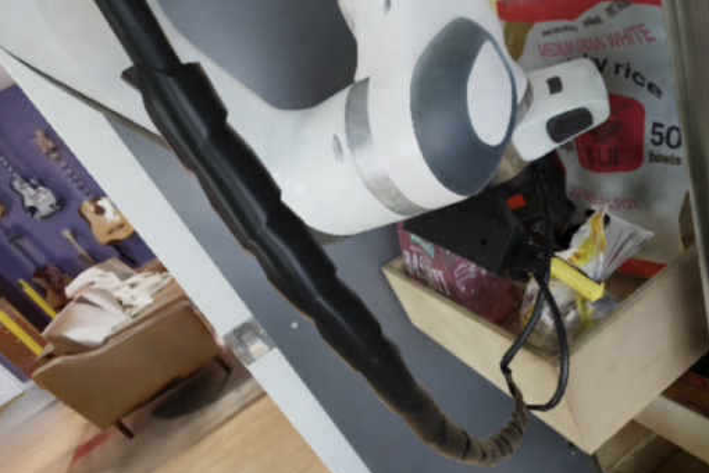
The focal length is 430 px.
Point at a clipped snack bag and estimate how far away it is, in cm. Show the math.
Position in the image: (610, 246)
Edge pixels: (584, 224), (623, 261)
Size in pixels = √((623 - 584)² + (261 - 224)²) = 54 px
True size ≈ 4.7 cm
Distance from the camera = focal length · true size / size in pixels = 430 · 4.7 / 54 = 37.4 cm
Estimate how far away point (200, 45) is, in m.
0.470
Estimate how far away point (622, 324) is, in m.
0.325
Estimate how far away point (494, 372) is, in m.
0.442
